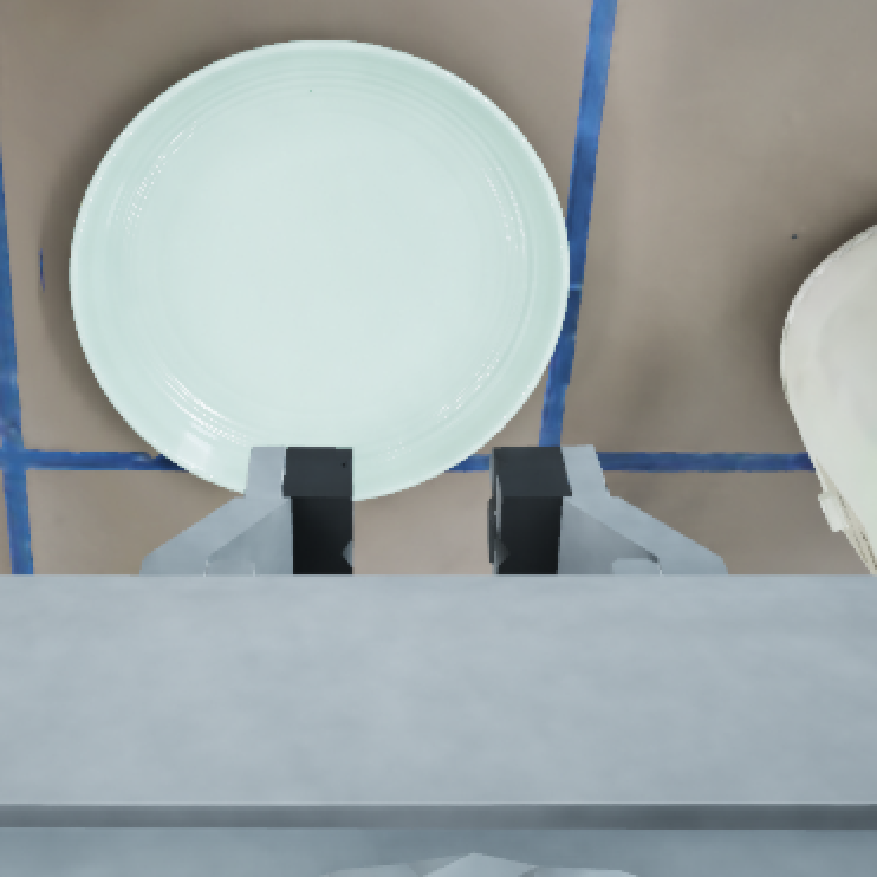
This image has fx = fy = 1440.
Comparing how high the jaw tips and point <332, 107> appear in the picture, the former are lower.
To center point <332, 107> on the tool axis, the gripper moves 21 mm left and 44 mm down.
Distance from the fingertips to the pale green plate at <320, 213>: 379 mm.
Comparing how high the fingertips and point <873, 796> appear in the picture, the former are higher.
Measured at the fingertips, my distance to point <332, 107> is 372 mm.
